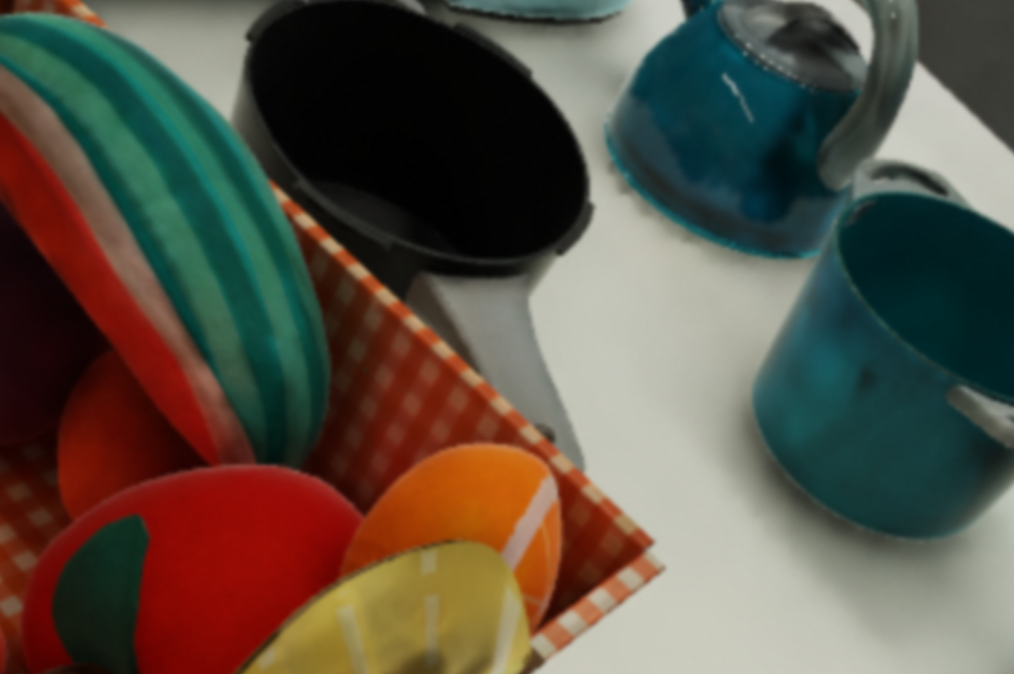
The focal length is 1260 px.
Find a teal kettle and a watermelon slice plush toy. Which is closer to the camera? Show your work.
Teal kettle: pixel (794, 158), depth ≈ 54.4 cm
Watermelon slice plush toy: pixel (132, 181), depth ≈ 28.5 cm
Compare the depths: 28.5 < 54.4
Closer to the camera: watermelon slice plush toy
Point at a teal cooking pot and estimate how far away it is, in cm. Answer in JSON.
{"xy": [922, 291], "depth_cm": 51.9}
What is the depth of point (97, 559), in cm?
27.0
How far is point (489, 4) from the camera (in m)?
0.614
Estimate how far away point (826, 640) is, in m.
0.434
